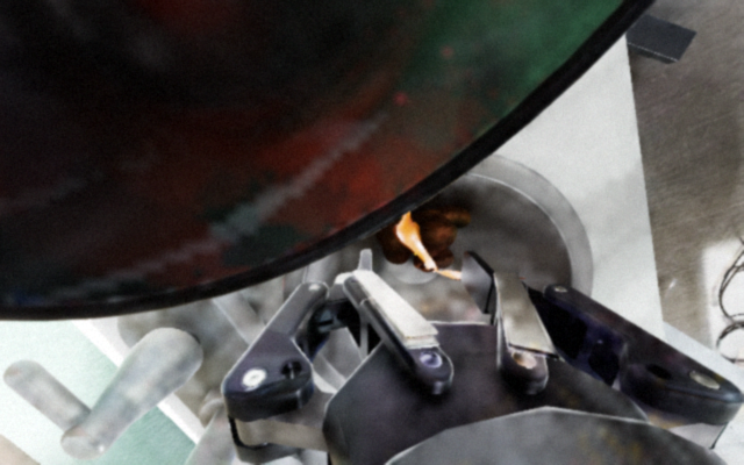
With respect to the gripper tips, the lateral displacement of point (429, 292) is 1.7 centimetres right.
Expressed in the hand's own frame, the displacement to point (102, 366) is 36.6 centimetres left, 18.9 centimetres down and 9.1 centimetres forward.
The gripper's remaining advance to be level with point (451, 290) is 2.0 centimetres.
